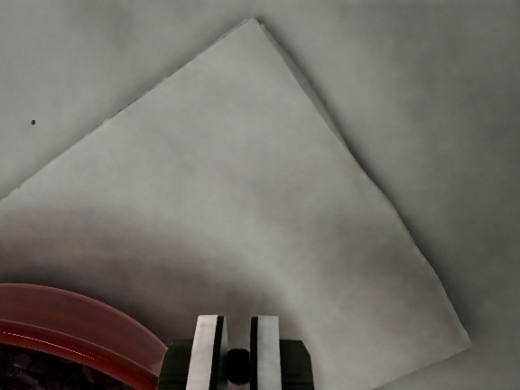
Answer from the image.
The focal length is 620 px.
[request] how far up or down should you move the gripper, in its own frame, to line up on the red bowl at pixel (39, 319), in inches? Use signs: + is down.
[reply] 0.4
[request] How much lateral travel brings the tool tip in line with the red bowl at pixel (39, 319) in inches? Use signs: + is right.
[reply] -2.4
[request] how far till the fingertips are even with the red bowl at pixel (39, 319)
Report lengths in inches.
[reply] 0.9
